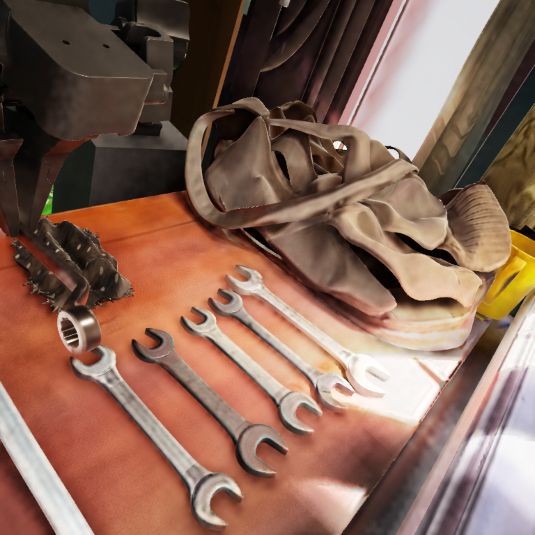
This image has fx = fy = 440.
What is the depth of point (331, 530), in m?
0.25
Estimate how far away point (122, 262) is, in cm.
36.9
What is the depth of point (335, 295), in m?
0.40
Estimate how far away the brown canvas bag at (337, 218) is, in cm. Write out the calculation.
True size ≈ 33.8 cm
Endpoints: (186, 154), (491, 285)
Apparent size = √((491 − 186)² + (285 − 154)²) = 332 px
Distance = focal length × true size ÷ apparent size = 440 × 33.8 ÷ 332 = 44.8 cm
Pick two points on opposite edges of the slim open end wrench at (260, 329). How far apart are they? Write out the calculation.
True size ≈ 12.4 cm
Endpoints: (217, 291), (330, 390)
Apparent size = √((330 − 217)² + (390 − 291)²) = 150 px
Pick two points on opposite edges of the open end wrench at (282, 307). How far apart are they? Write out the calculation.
True size ≈ 14.9 cm
Endpoints: (234, 268), (364, 373)
Apparent size = √((364 − 234)² + (373 − 268)²) = 167 px
